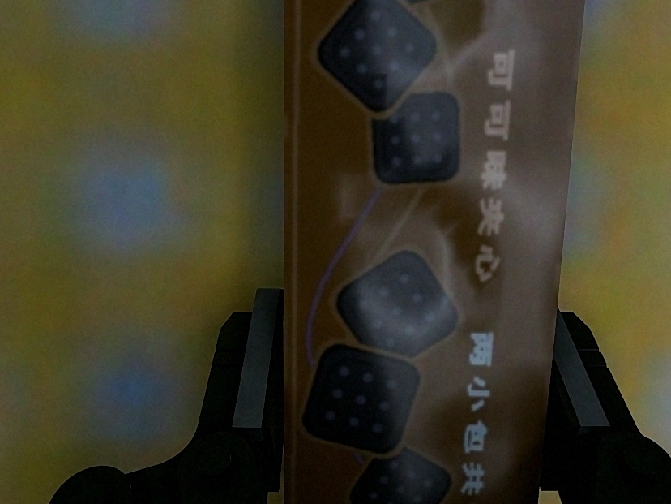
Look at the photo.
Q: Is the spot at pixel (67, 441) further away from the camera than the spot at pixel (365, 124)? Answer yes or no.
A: Yes
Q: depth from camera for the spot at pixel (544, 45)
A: The spot at pixel (544, 45) sits 91 mm from the camera.
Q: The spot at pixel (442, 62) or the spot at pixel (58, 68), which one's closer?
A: Between the spot at pixel (58, 68) and the spot at pixel (442, 62), the lens is nearest to the spot at pixel (442, 62).
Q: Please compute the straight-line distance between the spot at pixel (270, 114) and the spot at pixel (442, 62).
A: The distance of the spot at pixel (270, 114) from the spot at pixel (442, 62) is about 65 mm.
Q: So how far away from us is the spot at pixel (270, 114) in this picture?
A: The camera sees the spot at pixel (270, 114) at a depth of 145 mm.
